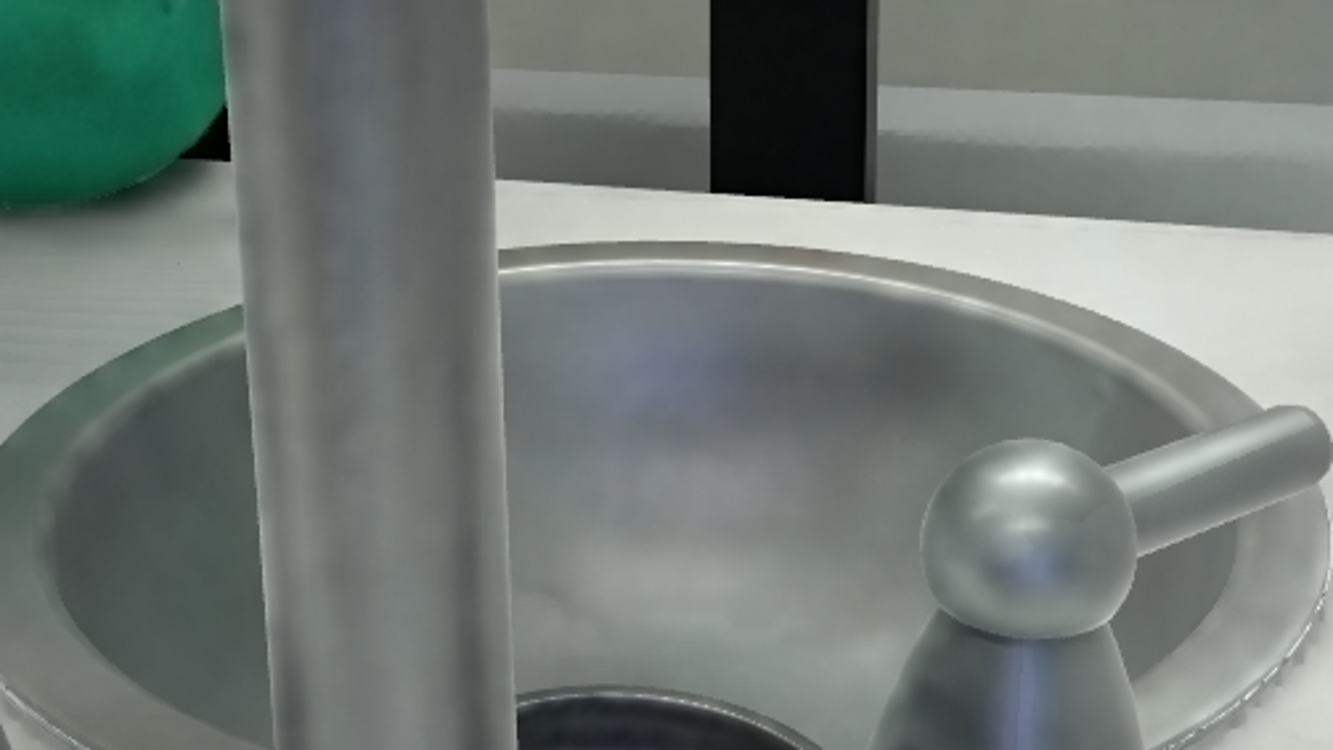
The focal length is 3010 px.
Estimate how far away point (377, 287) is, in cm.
22.0
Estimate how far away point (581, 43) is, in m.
1.945
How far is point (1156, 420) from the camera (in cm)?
40.0
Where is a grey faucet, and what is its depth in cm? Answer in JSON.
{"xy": [374, 319], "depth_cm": 22.1}
